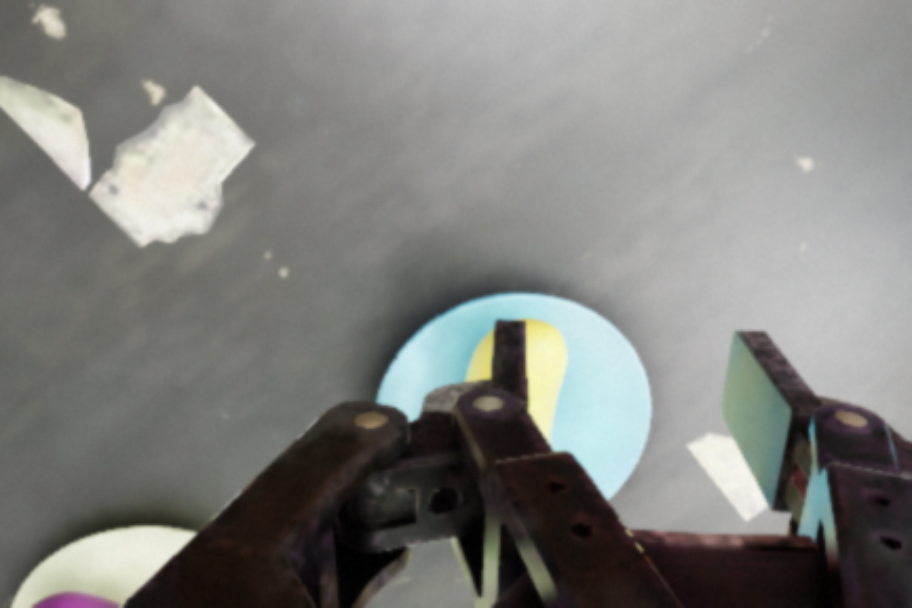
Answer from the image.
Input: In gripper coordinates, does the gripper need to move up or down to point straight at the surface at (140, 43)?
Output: up
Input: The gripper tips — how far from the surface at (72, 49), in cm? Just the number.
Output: 18.0
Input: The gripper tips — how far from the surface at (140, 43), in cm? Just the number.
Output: 16.7
